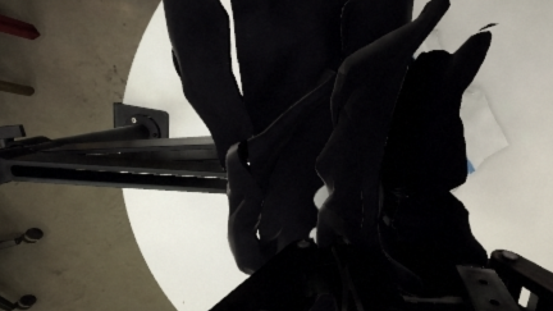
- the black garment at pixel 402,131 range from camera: 0.130 m.
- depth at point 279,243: 0.195 m.
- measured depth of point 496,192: 0.411 m.
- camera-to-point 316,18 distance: 0.150 m.
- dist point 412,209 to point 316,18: 0.106 m.
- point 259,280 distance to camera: 0.092 m.
